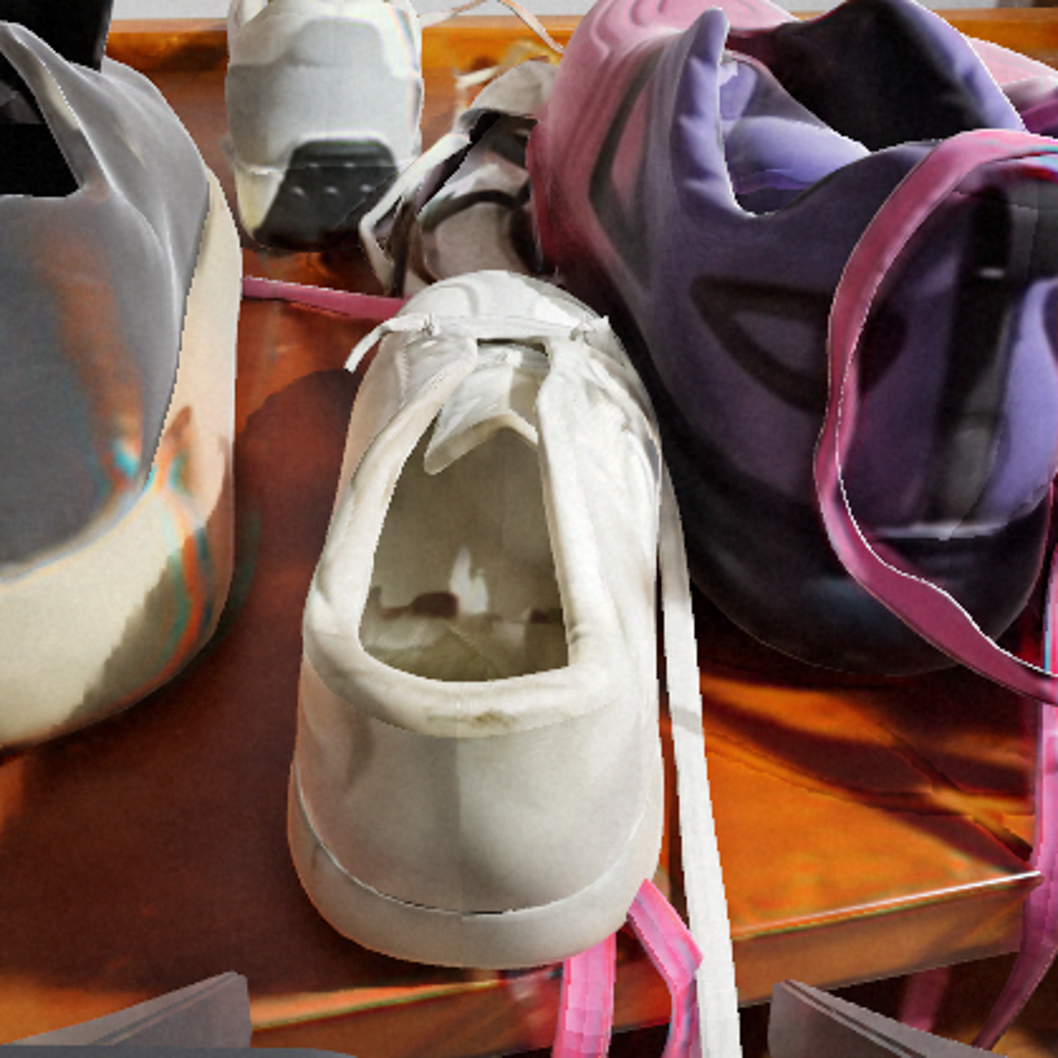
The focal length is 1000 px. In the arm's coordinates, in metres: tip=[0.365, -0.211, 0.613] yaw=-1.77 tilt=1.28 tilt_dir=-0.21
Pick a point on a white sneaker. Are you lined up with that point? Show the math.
White sneaker: pixel (463, 612)
Spot straight below the gripper: below the image
Offset right in the image ≈ -0.010 m
Offset up in the image ≈ 0.075 m
Image right, in the arm's axes = (cos(yaw), sin(yaw)) = (cos(-1.77), sin(-1.77)) = (-0.198, -0.980)
Image up, in the arm's axes = (-sin(yaw), cos(yaw)) = (0.980, -0.198)
Move = offset right × image right + offset up × image up = -0.010 × (-0.198, -0.980) + 0.075 × (0.980, -0.198) = (0.075, -0.005) m
Target = tip + move = (0.365, -0.211) + (0.075, -0.005) = (0.440, -0.216) m
Length of the move = √(0.075² + (-0.005)²) = 0.075 m
Lined up (within 0.02 m)? 0.075 ≥ 0.02, so no
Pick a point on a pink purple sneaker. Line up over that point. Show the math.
Pink purple sneaker: pixel (794, 309)
Spot straight below the gripper: below the image
Offset right in the image ≈ 0.054 m
Offset up in the image ≈ 0.111 m
Image right, in the arm's axes = (cos(yaw), sin(yaw)) = (cos(-1.77), sin(-1.77)) = (-0.198, -0.980)
Image up, in the arm's axes = (-sin(yaw), cos(yaw)) = (0.980, -0.198)
Move = offset right × image right + offset up × image up = 0.054 × (-0.198, -0.980) + 0.111 × (0.980, -0.198) = (0.098, -0.075) m
Target = tip + move = (0.365, -0.211) + (0.098, -0.075) = (0.463, -0.286) m
Length of the move = √(0.098² + (-0.075)²) = 0.123 m
Lined up before moving (within 0.02 m)? 0.123 ≥ 0.02, so no
